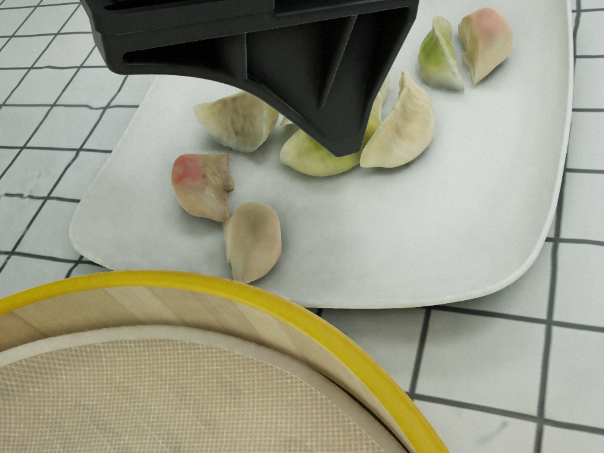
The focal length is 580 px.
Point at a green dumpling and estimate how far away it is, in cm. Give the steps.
Position in the image: (440, 59)
Edge pixels: (418, 59), (454, 52)
Span in pixels = √((454 − 418)² + (59 − 52)²) = 37 px
True span ≈ 2.0 cm
Distance from the camera = focal length × true span ÷ span in pixels = 580 × 2.0 ÷ 37 = 31.4 cm
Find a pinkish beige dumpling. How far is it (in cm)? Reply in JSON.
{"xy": [489, 41], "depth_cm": 29.2}
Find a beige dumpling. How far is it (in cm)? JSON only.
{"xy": [251, 115], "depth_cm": 30.2}
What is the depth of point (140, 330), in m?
0.23
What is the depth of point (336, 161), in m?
0.28
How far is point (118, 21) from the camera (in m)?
0.15
